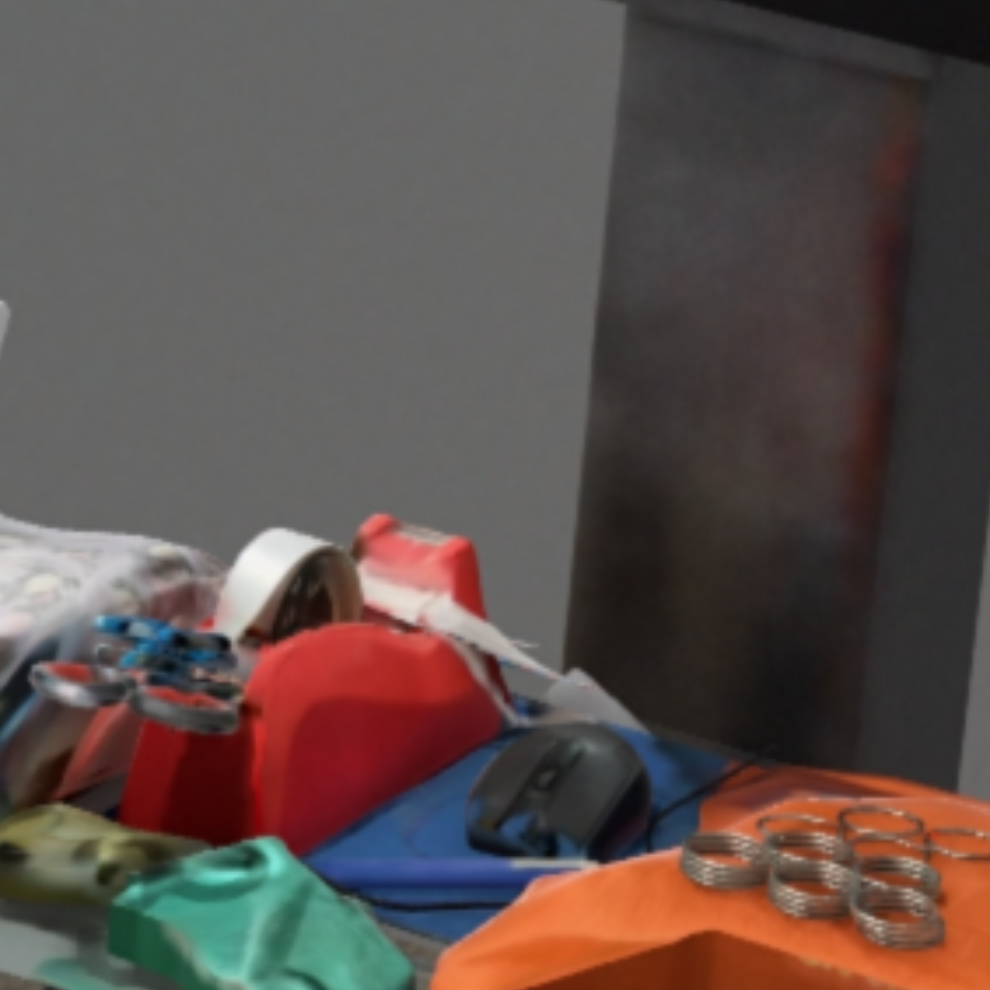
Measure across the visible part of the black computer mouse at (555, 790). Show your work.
Physical size: about 7.5 cm
Opposite edges: (472, 787), (650, 794)
Apparent size = sqrt((650 - 472)^2 + (794 - 787)^2) = 178 px
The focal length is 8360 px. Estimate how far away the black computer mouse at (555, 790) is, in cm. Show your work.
Depth = focal length * physical size / apparent size = 8360 * 7.5 / 178 = 352.2 cm
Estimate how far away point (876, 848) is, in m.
3.342
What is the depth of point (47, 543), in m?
3.414
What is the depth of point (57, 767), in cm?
337.9
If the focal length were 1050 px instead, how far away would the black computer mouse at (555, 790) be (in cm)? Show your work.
Depth = focal length * physical size / apparent size = 1050 * 7.5 / 178 = 44.2 cm
